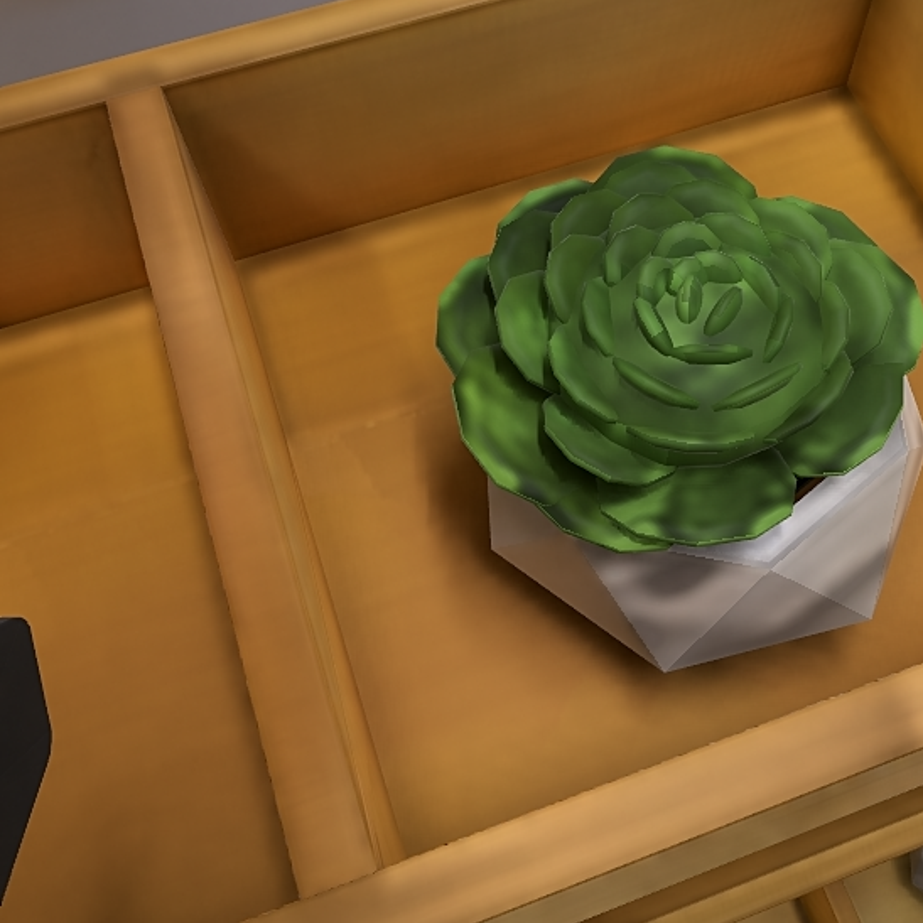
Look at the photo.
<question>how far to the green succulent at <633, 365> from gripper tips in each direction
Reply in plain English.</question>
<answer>In the tool frame, the green succulent at <633, 365> is offset from the fingertips by 1.2 cm right, 1.2 cm up and 4.7 cm forward.</answer>
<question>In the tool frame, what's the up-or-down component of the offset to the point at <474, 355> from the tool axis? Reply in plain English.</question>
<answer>In the end effector frame, the vertical misalignment between the approach axis and the point at <474, 355> is 0.9 cm up.</answer>
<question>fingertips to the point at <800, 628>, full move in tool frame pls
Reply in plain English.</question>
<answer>In the end effector's own frame, reaching the point at <800, 628> takes a move of 3.7 cm right, 2.7 cm down and 4.9 cm forward.</answer>
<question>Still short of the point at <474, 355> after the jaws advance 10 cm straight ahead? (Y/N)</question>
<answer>N.</answer>
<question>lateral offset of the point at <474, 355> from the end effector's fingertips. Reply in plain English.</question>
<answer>The lateral shift required before the jaws line up with the point at <474, 355> is 0.8 cm left.</answer>
